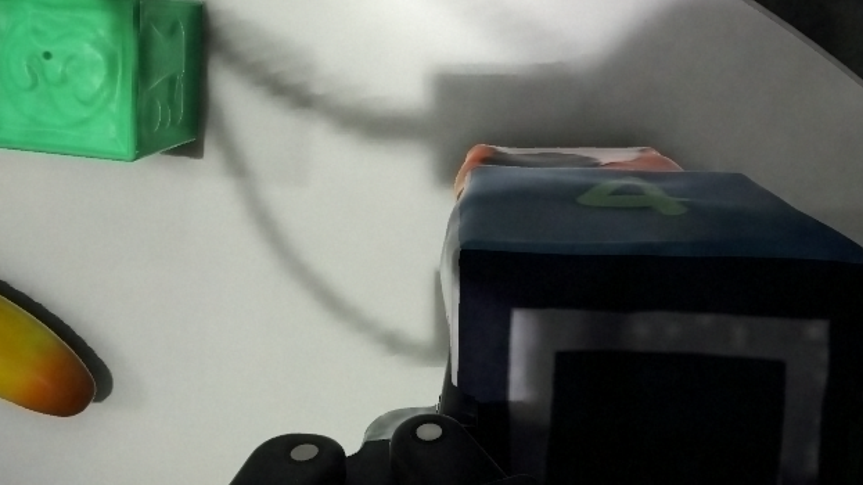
Prompt: How far does the TCP still need to travel forward to reach the level of the yellow banana at pixel (40, 378)?
Response: About 10.2 cm

Prompt: If you want to line up with the yellow banana at pixel (40, 378), is it a left or a right move?
Response: Left

Prompt: Estimate the camera's range to the green block at pixel (21, 93).
Response: About 23.4 cm

Prompt: how far to strafe and how far to raise or lower to aim at the green block at pixel (21, 93)
Response: Left: 18.2 cm, then up: 5.7 cm

